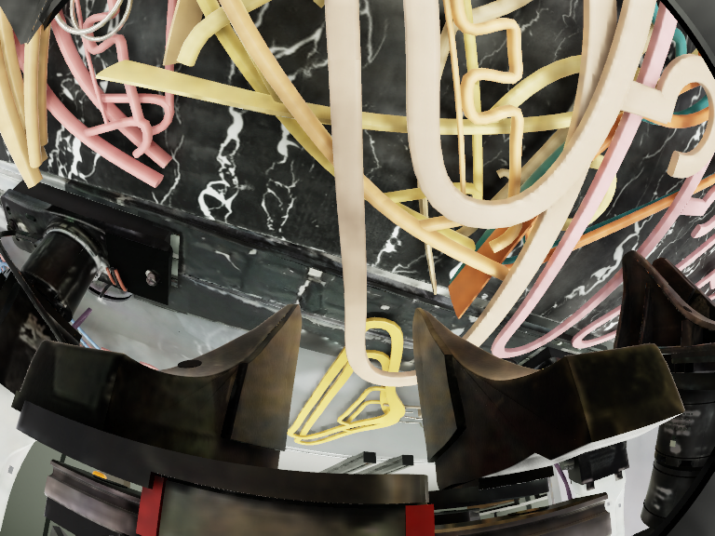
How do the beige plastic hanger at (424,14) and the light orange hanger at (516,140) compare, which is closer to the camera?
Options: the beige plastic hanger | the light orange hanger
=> the beige plastic hanger
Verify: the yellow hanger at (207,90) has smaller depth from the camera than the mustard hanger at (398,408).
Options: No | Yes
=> Yes
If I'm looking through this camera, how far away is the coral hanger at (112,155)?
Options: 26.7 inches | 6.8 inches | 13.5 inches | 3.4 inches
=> 6.8 inches
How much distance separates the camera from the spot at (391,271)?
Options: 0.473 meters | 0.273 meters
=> 0.273 meters
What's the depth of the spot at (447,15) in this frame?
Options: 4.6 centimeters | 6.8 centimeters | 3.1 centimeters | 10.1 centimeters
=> 10.1 centimeters
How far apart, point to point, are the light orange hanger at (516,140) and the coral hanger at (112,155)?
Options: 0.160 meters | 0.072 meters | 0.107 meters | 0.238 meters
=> 0.238 meters
